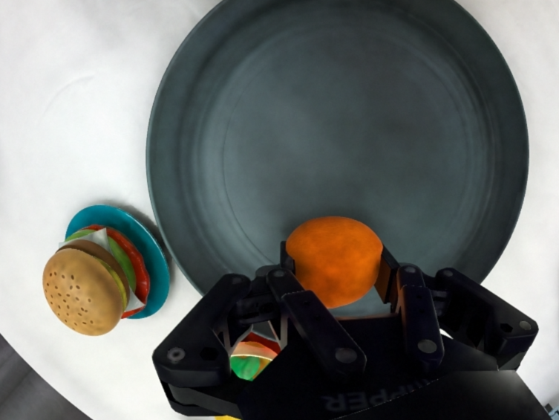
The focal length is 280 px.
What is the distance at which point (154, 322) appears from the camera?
221mm

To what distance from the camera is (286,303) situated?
0.096 meters

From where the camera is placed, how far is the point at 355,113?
0.542 ft

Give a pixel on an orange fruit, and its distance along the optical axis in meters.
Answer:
[334,251], 0.135 meters

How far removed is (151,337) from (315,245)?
0.625ft

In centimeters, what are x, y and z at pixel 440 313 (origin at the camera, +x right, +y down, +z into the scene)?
(7.8, 5.0, 11.6)

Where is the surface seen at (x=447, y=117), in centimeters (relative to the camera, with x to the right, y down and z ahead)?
(11.4, -6.3, 16.4)

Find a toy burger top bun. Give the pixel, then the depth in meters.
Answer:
(86, 280), 0.140 meters

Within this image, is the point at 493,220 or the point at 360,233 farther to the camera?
the point at 493,220

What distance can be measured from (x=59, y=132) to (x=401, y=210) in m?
0.266

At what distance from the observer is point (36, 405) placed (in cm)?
47.7

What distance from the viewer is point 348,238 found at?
13.9cm

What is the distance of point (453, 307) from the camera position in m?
0.119

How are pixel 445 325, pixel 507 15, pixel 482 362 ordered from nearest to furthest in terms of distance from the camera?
pixel 482 362
pixel 445 325
pixel 507 15

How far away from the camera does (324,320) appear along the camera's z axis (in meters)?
0.084

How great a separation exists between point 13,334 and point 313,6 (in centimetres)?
49.8

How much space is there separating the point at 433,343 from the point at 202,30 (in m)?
0.170

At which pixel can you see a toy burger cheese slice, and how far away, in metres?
[117,279], 0.157 metres

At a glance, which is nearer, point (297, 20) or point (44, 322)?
point (297, 20)

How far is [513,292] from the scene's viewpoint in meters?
0.217

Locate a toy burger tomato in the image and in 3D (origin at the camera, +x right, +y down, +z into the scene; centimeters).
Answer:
(131, 251), at (-10.4, 2.9, 18.0)

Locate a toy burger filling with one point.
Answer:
(90, 236)
